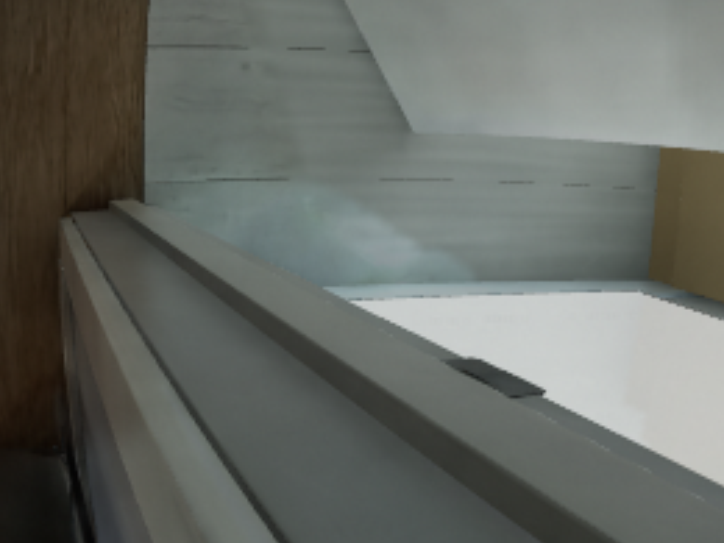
Please tell me the depth of the spot at (316, 313) as seen from the camera. (in millimeters)
Answer: Approximately 403 millimetres.
Can you tell if the spot at (683, 538) is closer to the camera than the spot at (352, 82)? True or false?
Answer: True
Give the depth of the spot at (263, 530) relative to the camera. (in millimeters)
Answer: It's about 213 millimetres away.
Give me the direct distance from the spot at (352, 82) to the spot at (683, 538). (in millimeters)
Answer: ~1184 millimetres
I need the depth offset of the spot at (474, 207) relative to the spot at (499, 101), please. (in millimeters)
Answer: My estimate is 393 millimetres.
